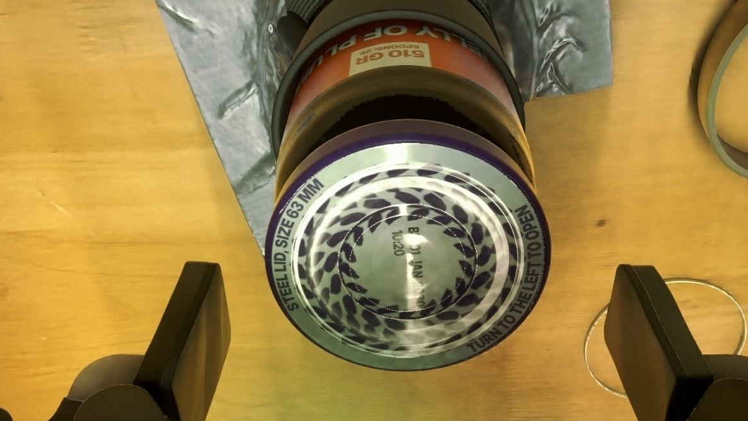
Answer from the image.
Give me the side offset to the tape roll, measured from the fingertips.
Right by 11.8 centimetres.

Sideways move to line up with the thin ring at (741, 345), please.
Right by 17.1 centimetres.

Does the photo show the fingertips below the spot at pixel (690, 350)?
No.

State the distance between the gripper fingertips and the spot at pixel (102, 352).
About 25.1 centimetres.

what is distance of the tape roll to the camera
About 25.4 centimetres.

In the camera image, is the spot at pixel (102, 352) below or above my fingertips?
Below.

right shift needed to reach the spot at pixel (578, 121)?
Yes.

